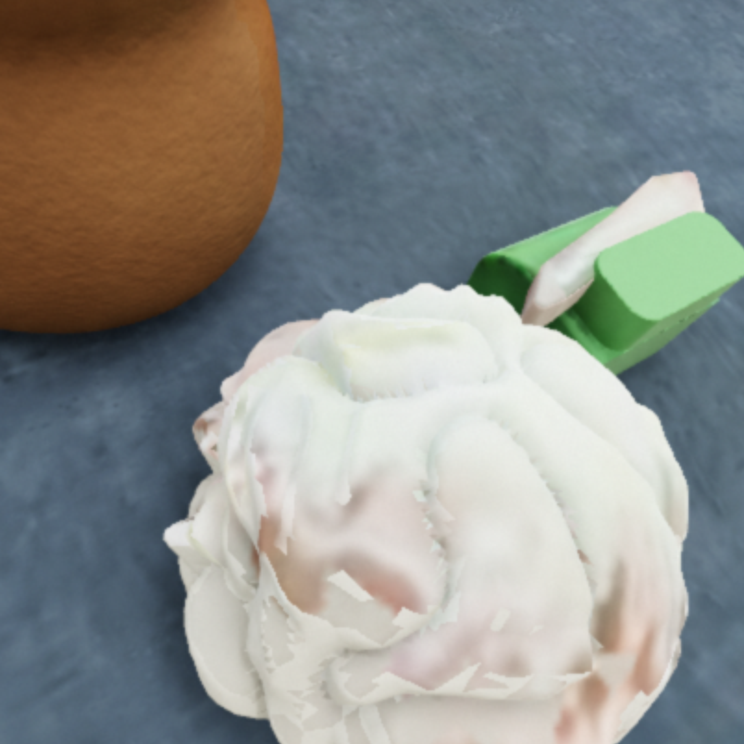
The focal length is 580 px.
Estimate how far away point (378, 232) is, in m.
0.245
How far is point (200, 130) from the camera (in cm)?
13.7
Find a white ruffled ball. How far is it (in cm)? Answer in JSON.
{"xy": [408, 446], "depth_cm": 10.3}
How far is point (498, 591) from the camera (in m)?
0.093
